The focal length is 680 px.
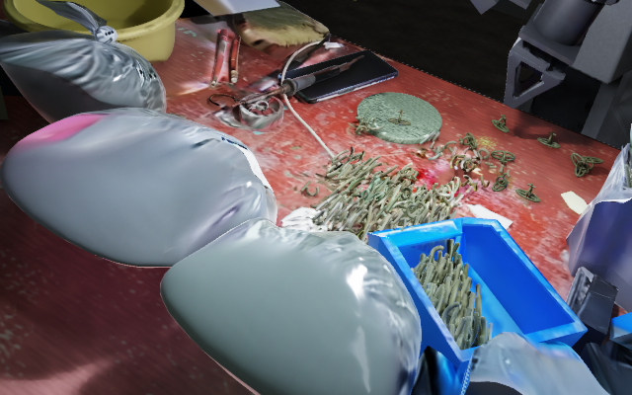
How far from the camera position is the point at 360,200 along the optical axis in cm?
71.5

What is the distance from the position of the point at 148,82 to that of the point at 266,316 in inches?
14.45

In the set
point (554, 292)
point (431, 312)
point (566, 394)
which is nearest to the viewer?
point (566, 394)

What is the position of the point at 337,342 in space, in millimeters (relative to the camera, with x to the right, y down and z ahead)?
(15, 99, 464)

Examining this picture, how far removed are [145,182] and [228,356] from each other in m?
0.206

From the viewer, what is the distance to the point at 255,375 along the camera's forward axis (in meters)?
0.451

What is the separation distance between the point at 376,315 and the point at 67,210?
0.913 feet

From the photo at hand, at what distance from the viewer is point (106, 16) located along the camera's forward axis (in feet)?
3.374

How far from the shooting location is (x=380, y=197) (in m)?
0.742

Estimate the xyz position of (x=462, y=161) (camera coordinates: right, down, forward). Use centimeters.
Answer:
(17.2, -4.2, 79.4)

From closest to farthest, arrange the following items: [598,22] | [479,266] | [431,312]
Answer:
1. [431,312]
2. [479,266]
3. [598,22]

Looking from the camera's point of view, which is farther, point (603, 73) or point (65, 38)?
point (603, 73)

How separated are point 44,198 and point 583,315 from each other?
471 millimetres

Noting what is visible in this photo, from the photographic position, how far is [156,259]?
0.549m

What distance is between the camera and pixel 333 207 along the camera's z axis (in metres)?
0.720

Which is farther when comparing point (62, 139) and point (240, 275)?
point (62, 139)

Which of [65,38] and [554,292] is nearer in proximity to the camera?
[554,292]

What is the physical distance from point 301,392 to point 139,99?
41.3cm

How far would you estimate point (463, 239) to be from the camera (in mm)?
694

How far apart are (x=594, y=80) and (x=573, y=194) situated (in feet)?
2.007

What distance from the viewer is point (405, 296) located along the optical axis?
0.520m

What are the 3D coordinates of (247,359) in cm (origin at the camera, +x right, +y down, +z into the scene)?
(-4.6, 11.0, 45.8)

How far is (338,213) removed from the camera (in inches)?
27.52
